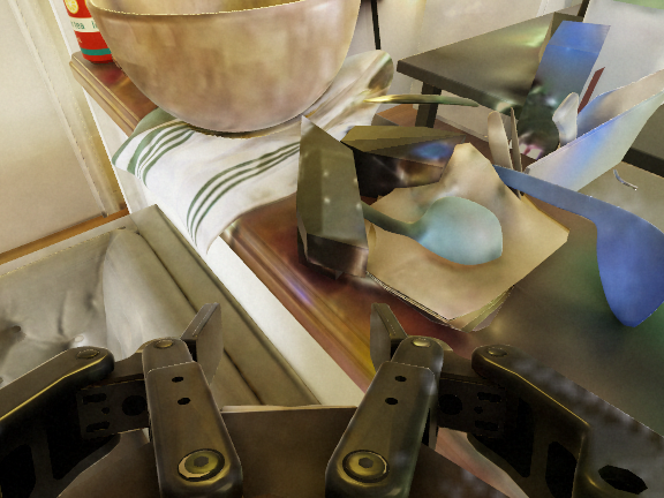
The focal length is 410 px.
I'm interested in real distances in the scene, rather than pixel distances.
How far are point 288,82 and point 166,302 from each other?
492mm

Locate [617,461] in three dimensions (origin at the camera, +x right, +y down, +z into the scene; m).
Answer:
(0.046, 0.035, 0.070)

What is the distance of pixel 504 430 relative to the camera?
10.8 cm

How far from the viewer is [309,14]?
33.5 centimetres

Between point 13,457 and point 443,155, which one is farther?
point 443,155

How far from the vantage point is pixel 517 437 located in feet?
0.364

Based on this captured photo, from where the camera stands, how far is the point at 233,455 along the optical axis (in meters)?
0.062

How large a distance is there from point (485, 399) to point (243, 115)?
353mm

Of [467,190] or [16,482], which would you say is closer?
[16,482]

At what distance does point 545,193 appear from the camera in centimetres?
33.0

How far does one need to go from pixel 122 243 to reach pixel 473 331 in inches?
29.42

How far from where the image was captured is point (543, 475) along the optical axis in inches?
3.56

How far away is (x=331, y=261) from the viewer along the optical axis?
0.290m

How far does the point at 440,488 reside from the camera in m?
0.066

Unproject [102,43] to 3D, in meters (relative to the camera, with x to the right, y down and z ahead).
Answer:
(-0.347, -0.310, 0.592)

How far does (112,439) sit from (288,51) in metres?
0.327

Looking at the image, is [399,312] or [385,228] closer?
[399,312]
